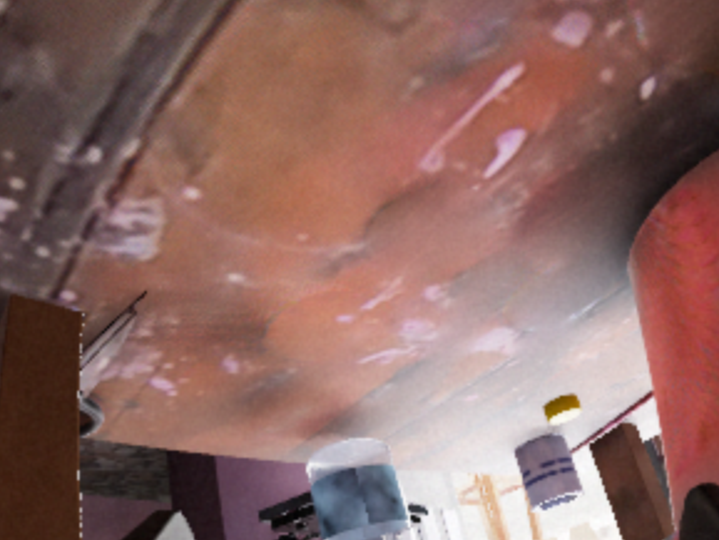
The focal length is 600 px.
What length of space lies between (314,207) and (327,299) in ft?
0.217

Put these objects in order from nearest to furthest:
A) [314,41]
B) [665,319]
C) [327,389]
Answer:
[314,41]
[665,319]
[327,389]

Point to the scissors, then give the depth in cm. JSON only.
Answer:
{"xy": [118, 332], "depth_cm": 27.2}

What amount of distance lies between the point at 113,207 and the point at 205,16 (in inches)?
3.41

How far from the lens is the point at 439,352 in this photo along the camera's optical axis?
1.180 feet

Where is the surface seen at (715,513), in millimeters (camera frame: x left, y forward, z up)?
(-56, 78, -38)

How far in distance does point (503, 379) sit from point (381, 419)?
93mm

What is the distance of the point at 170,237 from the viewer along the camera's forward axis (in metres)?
0.236

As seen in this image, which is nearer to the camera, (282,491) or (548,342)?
(548,342)

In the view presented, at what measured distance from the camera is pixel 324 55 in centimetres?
18.3

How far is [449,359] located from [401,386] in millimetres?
40

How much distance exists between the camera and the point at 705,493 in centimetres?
8.4

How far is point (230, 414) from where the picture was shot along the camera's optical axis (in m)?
0.375

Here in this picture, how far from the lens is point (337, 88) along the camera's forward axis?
0.195m

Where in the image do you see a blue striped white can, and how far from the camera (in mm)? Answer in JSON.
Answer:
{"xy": [551, 474], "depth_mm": 522}

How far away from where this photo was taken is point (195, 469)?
6.180ft

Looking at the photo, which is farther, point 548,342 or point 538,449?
point 538,449

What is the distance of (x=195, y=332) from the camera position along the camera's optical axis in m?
0.293

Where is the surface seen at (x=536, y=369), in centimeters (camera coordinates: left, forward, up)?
(-12.5, 41.2, -7.0)
